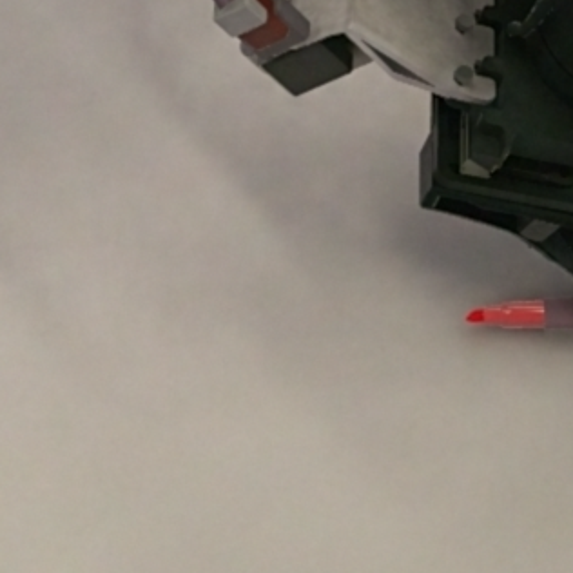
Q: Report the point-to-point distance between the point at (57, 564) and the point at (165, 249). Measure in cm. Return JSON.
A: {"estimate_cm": 13.5}
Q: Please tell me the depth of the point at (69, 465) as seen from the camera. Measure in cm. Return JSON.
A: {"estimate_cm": 59.2}
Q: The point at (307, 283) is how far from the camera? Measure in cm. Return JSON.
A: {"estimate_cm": 62.1}
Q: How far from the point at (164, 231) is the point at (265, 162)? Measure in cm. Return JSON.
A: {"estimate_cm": 5.0}
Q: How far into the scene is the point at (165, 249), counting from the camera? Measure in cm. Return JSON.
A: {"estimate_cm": 63.9}
